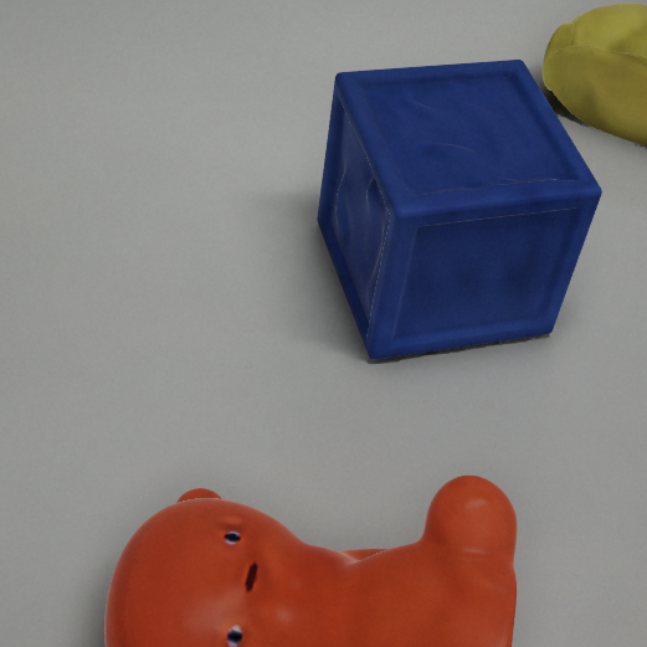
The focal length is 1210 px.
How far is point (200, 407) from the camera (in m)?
0.30
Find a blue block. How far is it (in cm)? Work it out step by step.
Pixel: (445, 244)
Edges: (438, 64), (479, 343)
Size in the image = √((479 − 438)² + (343 − 64)²) = 282 px
Real size ≈ 7.4 cm
Distance from the camera = focal length × real size ÷ size in the image = 1210 × 7.4 ÷ 282 = 31.8 cm
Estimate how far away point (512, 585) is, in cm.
23.0
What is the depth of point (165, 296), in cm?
32.7
